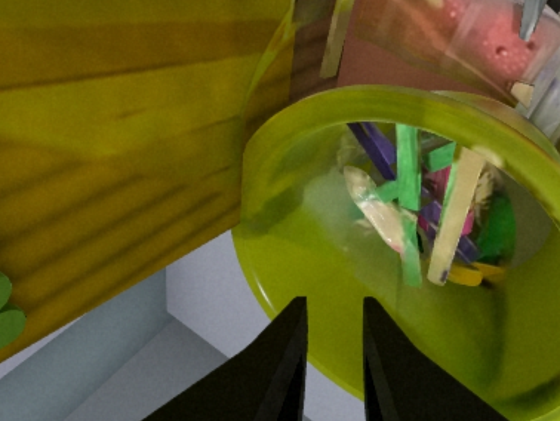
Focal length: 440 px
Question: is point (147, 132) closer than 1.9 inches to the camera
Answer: No.

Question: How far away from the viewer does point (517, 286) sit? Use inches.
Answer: Around 6.6 inches.

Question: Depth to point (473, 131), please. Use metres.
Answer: Around 0.092 metres.

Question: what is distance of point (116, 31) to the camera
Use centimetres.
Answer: Around 8.8 centimetres.

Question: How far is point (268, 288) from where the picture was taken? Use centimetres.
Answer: Around 17.7 centimetres.

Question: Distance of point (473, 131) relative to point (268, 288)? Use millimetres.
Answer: Around 108 millimetres.

